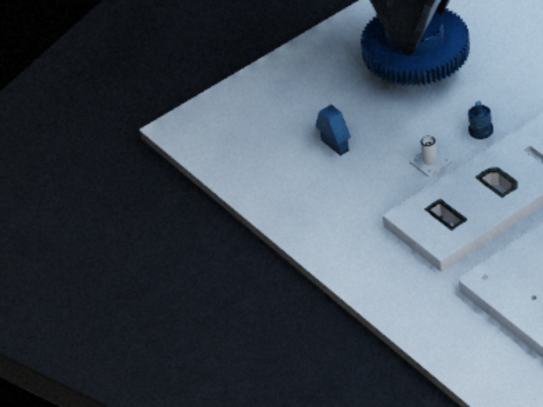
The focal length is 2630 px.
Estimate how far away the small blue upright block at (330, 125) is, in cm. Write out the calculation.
True size ≈ 2.8 cm
Endpoints: (324, 109), (342, 154)
Size in pixels = √((342 − 324)² + (154 − 109)²) = 48 px
Distance = focal length × true size / size in pixels = 2630 × 2.8 / 48 = 153.4 cm
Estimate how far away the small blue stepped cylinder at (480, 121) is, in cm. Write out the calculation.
True size ≈ 2.1 cm
Endpoints: (480, 103), (480, 139)
Size in pixels = 139 − 103 = 36 px
Distance = focal length × true size / size in pixels = 2630 × 2.1 / 36 = 153.4 cm
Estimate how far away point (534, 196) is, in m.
1.421
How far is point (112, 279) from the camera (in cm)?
142.1
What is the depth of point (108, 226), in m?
1.453
